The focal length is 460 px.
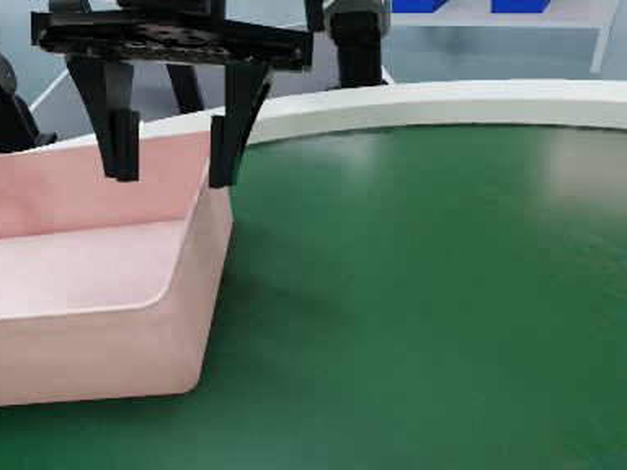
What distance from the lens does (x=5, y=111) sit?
723 millimetres

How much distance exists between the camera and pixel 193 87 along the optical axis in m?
0.806

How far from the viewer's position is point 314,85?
0.882m

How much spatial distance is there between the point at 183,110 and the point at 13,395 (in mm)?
611

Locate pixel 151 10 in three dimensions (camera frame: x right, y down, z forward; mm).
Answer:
(-85, -117, 238)

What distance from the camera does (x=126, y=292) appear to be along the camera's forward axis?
410 millimetres

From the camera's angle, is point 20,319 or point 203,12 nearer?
point 203,12

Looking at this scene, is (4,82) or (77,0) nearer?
(4,82)

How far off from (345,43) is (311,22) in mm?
497

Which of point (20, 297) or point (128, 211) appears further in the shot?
point (128, 211)

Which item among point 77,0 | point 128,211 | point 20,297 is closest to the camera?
point 20,297

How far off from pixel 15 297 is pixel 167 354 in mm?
227

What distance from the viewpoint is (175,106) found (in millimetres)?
880

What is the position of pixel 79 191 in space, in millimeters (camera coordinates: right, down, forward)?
(-244, -45, 471)

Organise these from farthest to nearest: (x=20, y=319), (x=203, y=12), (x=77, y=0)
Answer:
(x=77, y=0), (x=20, y=319), (x=203, y=12)

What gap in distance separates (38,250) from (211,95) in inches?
20.67

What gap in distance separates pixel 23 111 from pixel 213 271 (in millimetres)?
618

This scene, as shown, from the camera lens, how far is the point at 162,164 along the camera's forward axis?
17.90 inches

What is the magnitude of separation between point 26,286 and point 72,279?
45mm

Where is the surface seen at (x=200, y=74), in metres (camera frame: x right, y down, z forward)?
(-0.255, -0.358, 1.020)

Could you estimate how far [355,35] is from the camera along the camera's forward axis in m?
0.729

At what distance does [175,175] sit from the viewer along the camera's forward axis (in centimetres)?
46.2

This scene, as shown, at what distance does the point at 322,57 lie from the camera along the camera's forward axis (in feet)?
3.307
